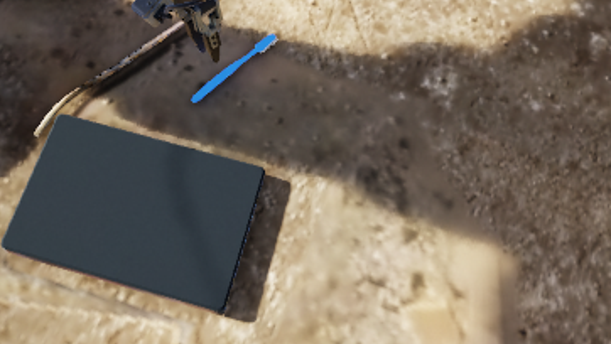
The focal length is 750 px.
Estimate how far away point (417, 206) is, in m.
1.05
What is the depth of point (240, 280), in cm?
100.4
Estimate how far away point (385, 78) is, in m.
1.14
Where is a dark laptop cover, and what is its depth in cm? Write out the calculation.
Pixel: (102, 179)
Edge pixels: (29, 177), (244, 240)
Apparent span = sqrt((244 - 29)^2 + (240 - 177)^2) = 224 px
Actual span: about 31.1 cm
Distance = focal length * actual span / apparent span = 750 * 31.1 / 224 = 104.1 cm
